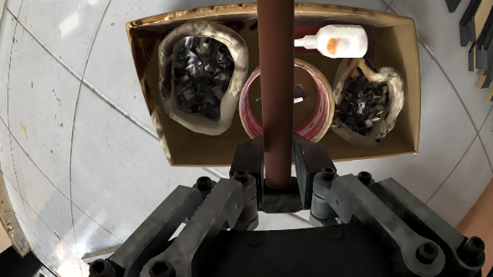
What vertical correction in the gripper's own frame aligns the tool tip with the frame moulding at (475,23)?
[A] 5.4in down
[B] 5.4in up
[B]
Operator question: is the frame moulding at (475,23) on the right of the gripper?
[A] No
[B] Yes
[B]
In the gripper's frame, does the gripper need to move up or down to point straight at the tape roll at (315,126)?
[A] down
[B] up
[A]
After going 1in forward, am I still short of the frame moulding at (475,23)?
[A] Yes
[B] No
[A]
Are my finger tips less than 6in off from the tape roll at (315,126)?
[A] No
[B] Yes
[B]
